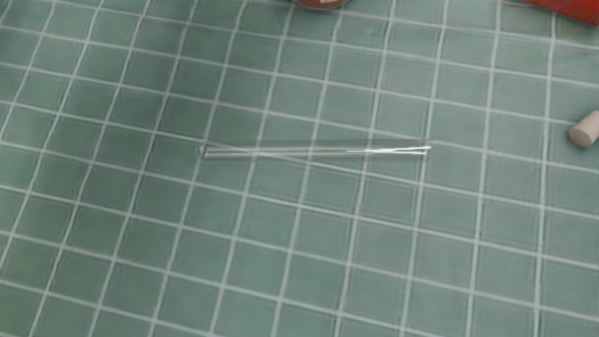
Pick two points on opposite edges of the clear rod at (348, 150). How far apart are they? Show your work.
Physical span ≈ 19.5 cm
Edge pixels: (196, 152), (431, 150)
Apparent span = √((431 - 196)² + (152 - 150)²) = 235 px
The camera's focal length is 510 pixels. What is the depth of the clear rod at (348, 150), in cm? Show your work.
Distance from the camera = focal length · physical span / apparent span = 510 · 19.5 / 235 = 42.3 cm
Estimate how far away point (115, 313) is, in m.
0.415
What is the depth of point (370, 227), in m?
0.420
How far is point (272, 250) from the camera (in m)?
0.421
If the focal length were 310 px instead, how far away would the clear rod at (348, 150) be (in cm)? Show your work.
Distance from the camera = focal length · physical span / apparent span = 310 · 19.5 / 235 = 25.7 cm
